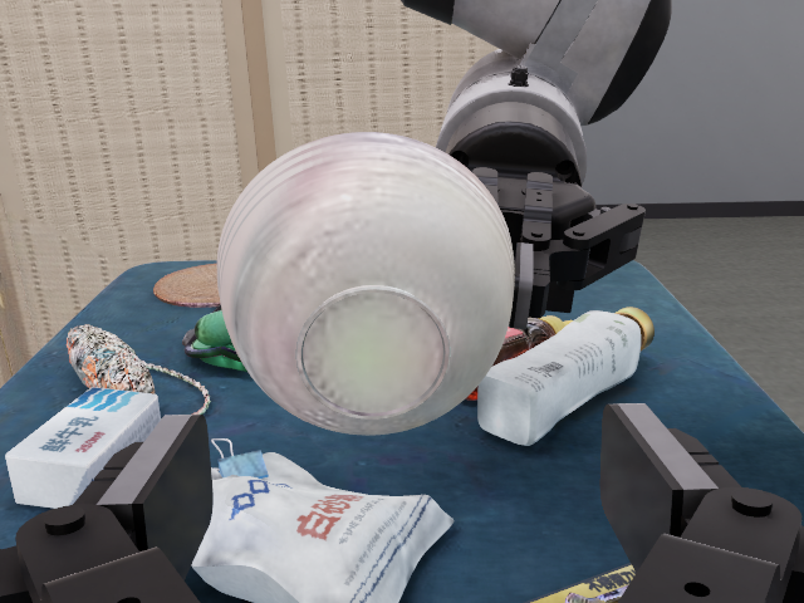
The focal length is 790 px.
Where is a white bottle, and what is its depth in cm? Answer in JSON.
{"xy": [552, 386], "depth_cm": 61.5}
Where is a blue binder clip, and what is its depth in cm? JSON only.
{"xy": [256, 466], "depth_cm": 53.5}
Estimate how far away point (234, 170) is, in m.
1.428
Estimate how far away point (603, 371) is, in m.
0.681
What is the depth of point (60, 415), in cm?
60.1
